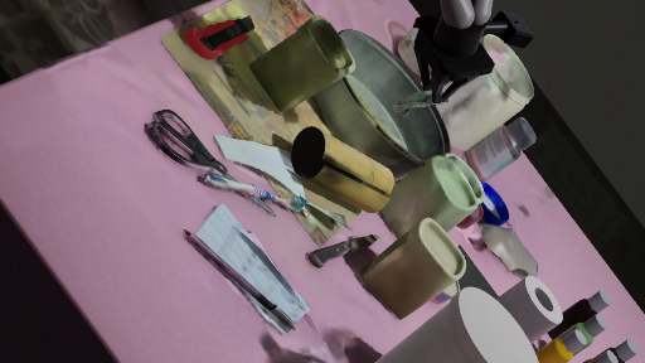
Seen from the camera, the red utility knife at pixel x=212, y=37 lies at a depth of 10 ft.
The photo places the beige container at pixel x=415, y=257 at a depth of 10 ft.
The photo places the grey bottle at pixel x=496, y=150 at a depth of 12 ft.
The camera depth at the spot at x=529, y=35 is 10 ft.
